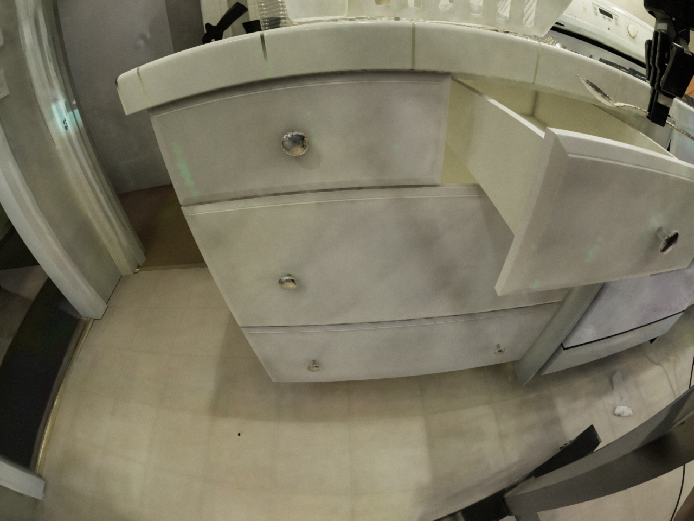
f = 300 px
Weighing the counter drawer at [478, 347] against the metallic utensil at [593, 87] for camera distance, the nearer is the metallic utensil.
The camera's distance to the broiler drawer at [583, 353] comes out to 647 mm.
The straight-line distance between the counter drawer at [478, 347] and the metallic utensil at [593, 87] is 640 mm.
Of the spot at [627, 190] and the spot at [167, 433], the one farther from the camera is the spot at [167, 433].
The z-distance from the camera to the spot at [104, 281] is 1172 mm.
